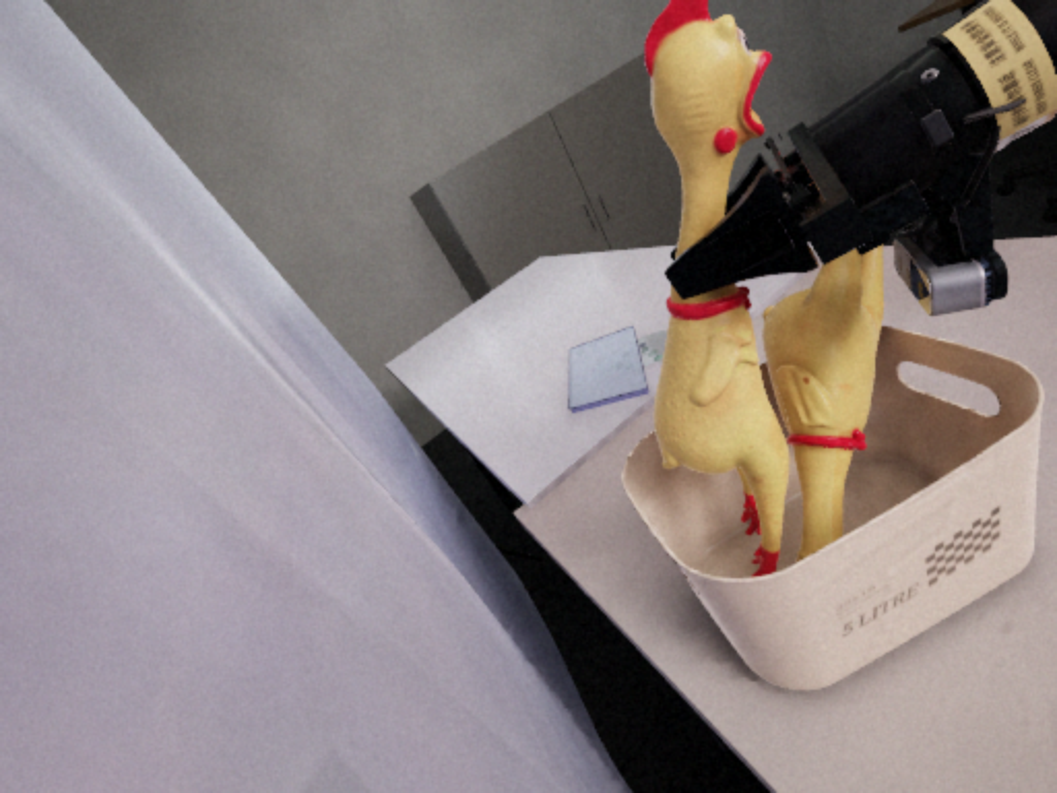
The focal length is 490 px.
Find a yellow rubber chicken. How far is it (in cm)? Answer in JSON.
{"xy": [694, 411], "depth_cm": 30.7}
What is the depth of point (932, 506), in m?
0.274
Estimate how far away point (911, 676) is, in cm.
32.5
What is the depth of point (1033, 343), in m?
0.487
